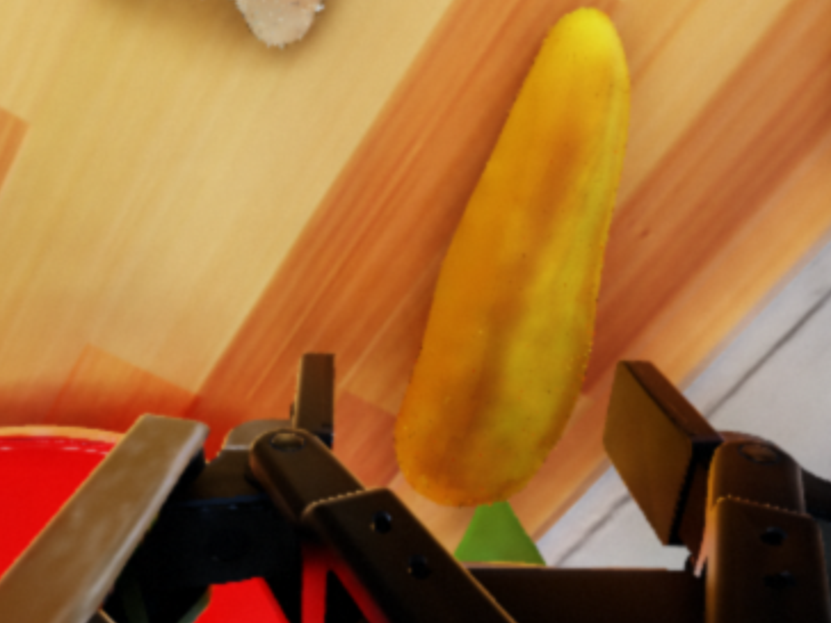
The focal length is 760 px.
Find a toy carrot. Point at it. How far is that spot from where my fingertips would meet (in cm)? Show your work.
Where the fingertips would meet: at (468, 386), depth ≈ 16.9 cm
Toy carrot: at (510, 245), depth ≈ 14.9 cm
Ahead = object depth - fingertip depth = 14.9 - 16.9 = -2.0 cm
Right of the fingertips ≈ 0.4 cm
Down from the fingertips ≈ -2.8 cm
Distance = √(ahead² + right² + down²) = √((-2.0)² + 0.4² + (-2.8)²) = 3.5 cm
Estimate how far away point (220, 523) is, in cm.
11.4
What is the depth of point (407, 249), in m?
0.177
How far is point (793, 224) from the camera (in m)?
0.184
